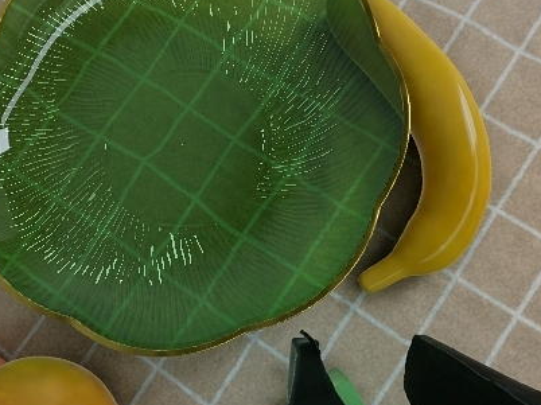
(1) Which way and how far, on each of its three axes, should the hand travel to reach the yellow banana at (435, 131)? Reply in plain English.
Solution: The hand-frame displacement from the fingertips to the yellow banana is 67 mm to the right, 71 mm up and 96 mm forward.
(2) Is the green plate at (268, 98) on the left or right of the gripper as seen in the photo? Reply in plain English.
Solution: Relative to the gripper, the green plate is on the left.
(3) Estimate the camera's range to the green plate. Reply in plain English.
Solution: The green plate sits 228 mm from the camera.
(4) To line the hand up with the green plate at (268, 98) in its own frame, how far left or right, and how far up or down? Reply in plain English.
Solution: The in-plane displacement from the gripper axis to the green plate at (268, 98) amounts to 17 mm to the left and 90 mm up.
